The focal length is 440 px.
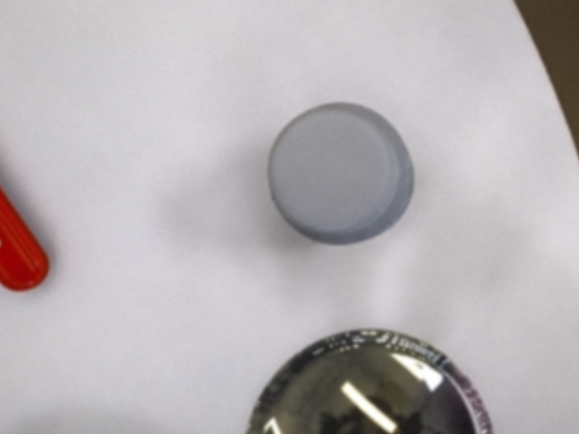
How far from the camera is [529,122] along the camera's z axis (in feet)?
0.489

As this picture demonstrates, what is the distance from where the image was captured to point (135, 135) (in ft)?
0.600

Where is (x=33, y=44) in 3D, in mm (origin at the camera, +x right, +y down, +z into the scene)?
(-97, -70, 190)

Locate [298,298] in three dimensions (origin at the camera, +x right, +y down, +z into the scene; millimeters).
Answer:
(6, 29, 173)

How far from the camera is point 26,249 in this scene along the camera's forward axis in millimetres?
185

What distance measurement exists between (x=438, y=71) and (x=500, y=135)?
0.034 meters

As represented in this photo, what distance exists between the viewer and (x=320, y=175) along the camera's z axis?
3.78 inches

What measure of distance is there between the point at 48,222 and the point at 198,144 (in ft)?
0.208

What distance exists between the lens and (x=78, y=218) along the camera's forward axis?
189 mm

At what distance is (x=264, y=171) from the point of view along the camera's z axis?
0.173 meters

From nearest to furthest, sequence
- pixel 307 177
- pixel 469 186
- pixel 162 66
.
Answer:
pixel 307 177
pixel 469 186
pixel 162 66

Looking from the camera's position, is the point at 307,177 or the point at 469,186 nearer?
the point at 307,177

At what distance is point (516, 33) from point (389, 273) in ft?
0.345

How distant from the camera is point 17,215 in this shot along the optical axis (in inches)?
7.43

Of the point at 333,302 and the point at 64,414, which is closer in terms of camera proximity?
the point at 333,302

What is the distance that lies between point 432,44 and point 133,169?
0.125m

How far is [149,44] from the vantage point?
0.180 meters

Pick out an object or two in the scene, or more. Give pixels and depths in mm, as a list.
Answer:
- grey stepped cylinder (311, 166): 96 mm
